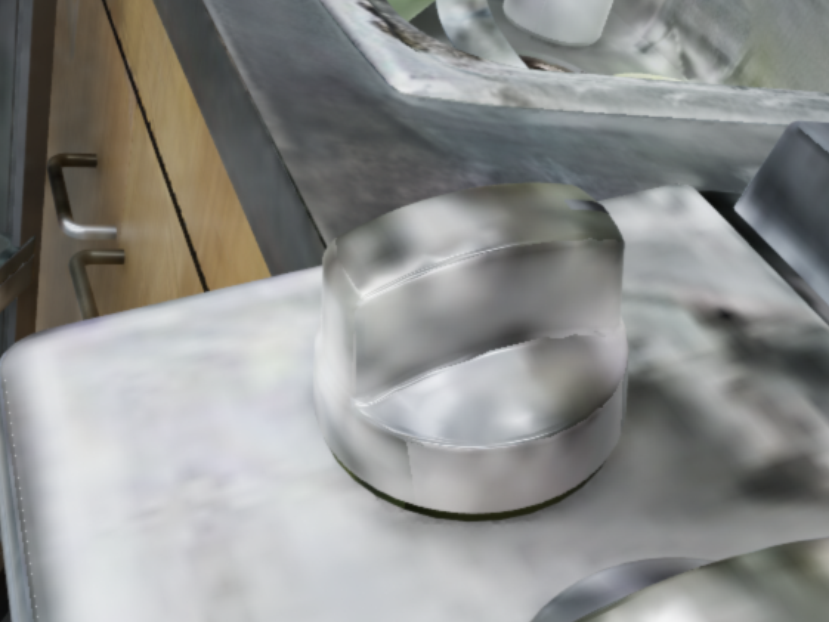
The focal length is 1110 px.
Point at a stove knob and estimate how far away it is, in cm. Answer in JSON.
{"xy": [436, 359], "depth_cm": 15.8}
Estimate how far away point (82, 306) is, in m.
0.679
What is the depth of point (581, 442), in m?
0.158
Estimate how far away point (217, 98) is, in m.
0.437
